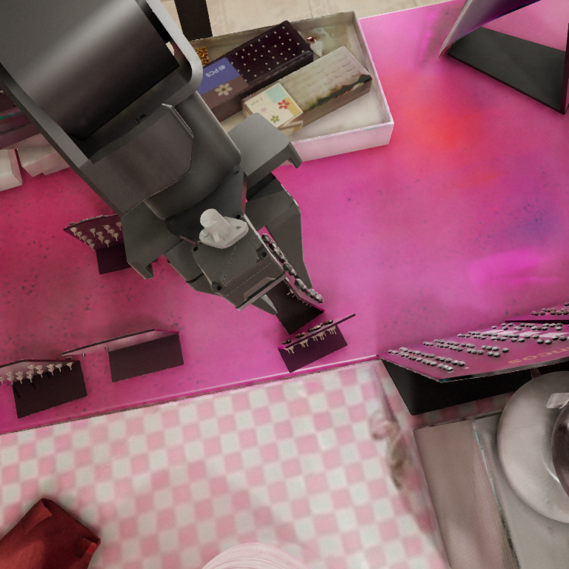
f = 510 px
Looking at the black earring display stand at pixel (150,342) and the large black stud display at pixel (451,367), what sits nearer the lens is the large black stud display.
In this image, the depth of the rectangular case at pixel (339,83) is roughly 46.5 cm.
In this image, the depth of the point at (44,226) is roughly 47.0 cm.
